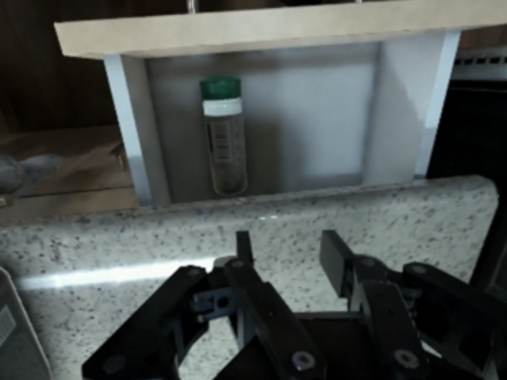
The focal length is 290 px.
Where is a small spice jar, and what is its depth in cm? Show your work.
Position in the image: (225, 181)
Edges: (208, 148), (244, 145)
Apparent span = sqrt((244 - 208)**2 + (148 - 145)**2) = 36 px
True span ~ 3.8 cm
Distance = focal length * true span / apparent span = 290 * 3.8 / 36 = 30.6 cm
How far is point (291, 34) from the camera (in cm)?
19.5
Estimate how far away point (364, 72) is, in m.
0.309
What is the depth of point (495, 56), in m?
0.220
